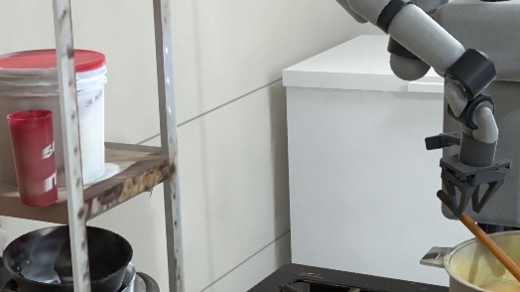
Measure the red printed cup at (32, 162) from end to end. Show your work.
Actual size ≈ 14.3 cm
Opposite edges: (29, 110), (35, 206)
Size in the image = √((35 - 29)² + (206 - 110)²) = 96 px
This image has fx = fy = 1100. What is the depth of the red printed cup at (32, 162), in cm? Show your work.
Distance = focal length · actual size / size in the image = 1100 · 14.3 / 96 = 163.9 cm
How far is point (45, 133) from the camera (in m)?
1.57
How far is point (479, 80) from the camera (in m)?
1.70
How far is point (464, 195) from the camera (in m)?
1.81
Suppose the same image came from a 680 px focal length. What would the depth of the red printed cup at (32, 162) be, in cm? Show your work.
Distance = focal length · actual size / size in the image = 680 · 14.3 / 96 = 101.3 cm
